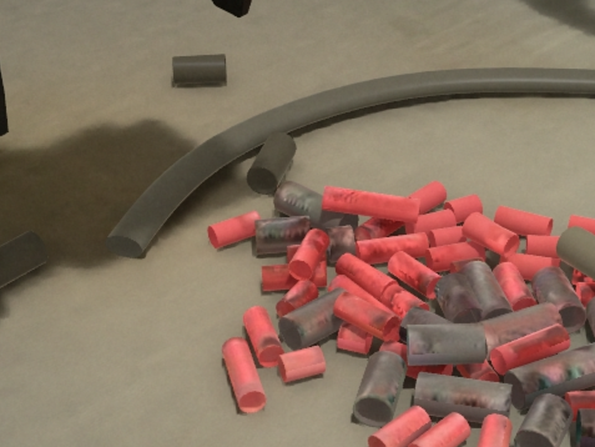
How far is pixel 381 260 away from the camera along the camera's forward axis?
0.380 m

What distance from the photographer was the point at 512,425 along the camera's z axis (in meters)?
0.312

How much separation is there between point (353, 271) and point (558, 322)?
0.067m

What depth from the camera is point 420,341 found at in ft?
1.053

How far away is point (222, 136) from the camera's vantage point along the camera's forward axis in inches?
17.20

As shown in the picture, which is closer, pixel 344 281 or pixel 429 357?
pixel 429 357

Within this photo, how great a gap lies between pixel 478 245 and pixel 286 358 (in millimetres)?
82

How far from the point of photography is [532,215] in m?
0.390

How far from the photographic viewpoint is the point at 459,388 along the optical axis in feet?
1.035

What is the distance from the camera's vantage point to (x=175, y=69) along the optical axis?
0.489 meters

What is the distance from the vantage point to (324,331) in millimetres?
347

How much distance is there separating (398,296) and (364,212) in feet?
0.130

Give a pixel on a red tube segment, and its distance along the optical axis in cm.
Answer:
(382,441), 30.5 cm

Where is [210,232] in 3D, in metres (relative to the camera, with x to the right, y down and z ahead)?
(-0.030, 0.003, 0.396)

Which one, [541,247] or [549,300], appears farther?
[541,247]

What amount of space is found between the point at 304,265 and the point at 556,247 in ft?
0.260

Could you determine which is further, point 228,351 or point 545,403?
point 228,351

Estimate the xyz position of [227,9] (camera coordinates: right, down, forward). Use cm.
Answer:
(-2.1, -6.5, 35.1)

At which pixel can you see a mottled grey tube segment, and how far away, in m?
(472, 401), 0.314 m
